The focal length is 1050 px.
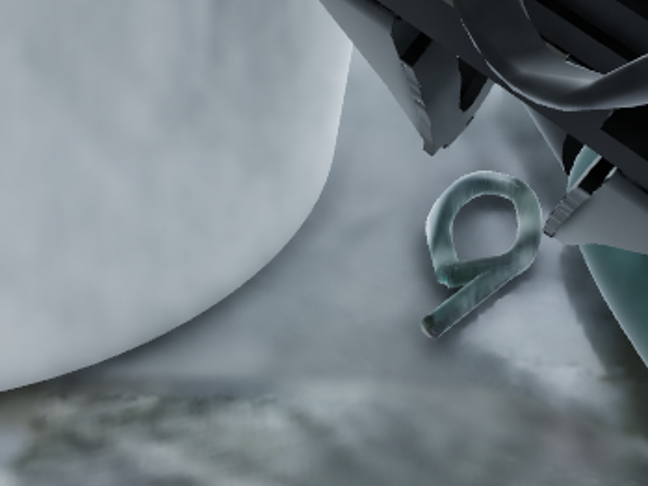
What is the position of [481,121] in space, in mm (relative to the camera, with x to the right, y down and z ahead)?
(54, -42, 362)

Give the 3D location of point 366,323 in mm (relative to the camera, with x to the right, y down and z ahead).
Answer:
(11, 21, 280)

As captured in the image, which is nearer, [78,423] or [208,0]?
[208,0]

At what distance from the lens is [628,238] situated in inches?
6.68

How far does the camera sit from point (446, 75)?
0.18 metres

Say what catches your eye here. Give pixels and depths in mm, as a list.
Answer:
- looped rod (437, 321): 273 mm

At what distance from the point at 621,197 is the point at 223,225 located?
12.7 cm

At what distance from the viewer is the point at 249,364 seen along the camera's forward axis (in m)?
0.27

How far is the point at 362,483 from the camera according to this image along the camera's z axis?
0.24 metres

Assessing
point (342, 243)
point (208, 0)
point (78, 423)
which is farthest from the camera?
point (342, 243)

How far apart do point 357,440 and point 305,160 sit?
0.08m

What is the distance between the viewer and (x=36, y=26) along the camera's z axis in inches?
7.34

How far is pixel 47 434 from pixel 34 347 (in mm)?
20

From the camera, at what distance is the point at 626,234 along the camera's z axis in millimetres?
168

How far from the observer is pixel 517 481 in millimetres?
246

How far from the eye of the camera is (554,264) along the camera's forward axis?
0.31m

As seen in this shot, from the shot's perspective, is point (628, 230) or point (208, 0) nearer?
point (628, 230)

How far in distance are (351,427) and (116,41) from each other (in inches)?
4.28
